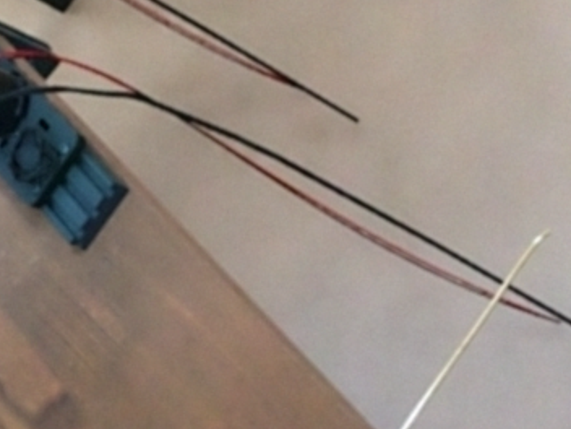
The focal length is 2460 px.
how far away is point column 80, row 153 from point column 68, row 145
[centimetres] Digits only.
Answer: 1
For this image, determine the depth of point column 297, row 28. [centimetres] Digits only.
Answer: 295
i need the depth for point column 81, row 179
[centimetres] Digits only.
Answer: 191
